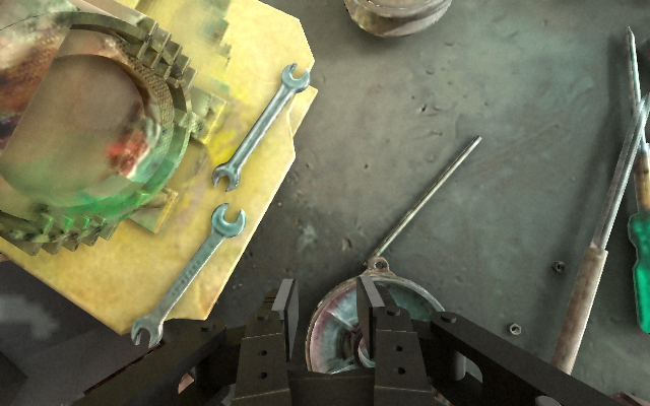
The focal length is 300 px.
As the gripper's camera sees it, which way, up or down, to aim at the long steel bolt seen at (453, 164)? Up in the wrist-cam view.
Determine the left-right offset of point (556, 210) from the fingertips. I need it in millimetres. That's 177 millimetres right.
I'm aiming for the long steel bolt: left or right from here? Right.
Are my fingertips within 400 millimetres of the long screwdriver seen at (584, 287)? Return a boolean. True
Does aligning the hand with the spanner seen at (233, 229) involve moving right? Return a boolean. False
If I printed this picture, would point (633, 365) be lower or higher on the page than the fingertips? In the picture, point (633, 365) appears lower than the fingertips.
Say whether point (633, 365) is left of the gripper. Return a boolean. False
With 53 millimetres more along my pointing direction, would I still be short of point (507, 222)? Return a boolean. True
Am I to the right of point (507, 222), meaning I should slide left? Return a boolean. False
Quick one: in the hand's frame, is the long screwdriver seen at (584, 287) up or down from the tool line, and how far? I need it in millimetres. Move the gripper 17 millimetres down.
